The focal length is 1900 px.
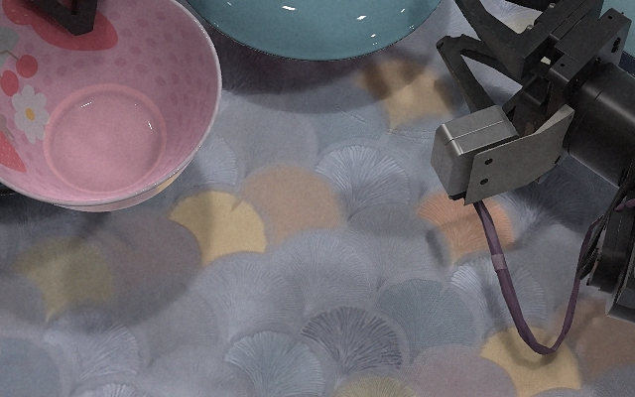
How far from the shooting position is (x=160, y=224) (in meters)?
1.116

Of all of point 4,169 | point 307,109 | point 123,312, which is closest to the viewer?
point 4,169

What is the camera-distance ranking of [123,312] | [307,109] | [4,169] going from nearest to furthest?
1. [4,169]
2. [123,312]
3. [307,109]

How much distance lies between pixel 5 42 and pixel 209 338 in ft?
0.665

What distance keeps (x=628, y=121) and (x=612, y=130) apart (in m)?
0.010

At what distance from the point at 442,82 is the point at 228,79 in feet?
0.435

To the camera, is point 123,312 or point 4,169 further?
point 123,312

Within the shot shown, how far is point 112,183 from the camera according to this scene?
3.473 ft

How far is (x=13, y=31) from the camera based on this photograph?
104.3 centimetres

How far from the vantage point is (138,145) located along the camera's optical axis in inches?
42.14

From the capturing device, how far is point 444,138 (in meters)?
1.042

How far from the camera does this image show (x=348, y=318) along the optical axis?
109.8 cm

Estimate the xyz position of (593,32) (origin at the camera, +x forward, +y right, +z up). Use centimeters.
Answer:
(105.7, 15.3, 9.2)

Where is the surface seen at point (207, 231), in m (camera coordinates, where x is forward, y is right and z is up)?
(1.117, -0.064, -0.020)

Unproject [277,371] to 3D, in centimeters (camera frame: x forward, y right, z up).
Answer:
(107.7, -2.3, -9.8)

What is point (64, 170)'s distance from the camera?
106.1cm

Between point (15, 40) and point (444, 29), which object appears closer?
point (15, 40)

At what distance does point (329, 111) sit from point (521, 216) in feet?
0.438

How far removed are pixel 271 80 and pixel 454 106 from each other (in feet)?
0.375

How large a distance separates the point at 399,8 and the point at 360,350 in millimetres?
205

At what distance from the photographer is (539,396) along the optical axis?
1.085m

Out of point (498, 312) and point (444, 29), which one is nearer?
point (498, 312)

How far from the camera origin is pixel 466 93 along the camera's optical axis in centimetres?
113.0
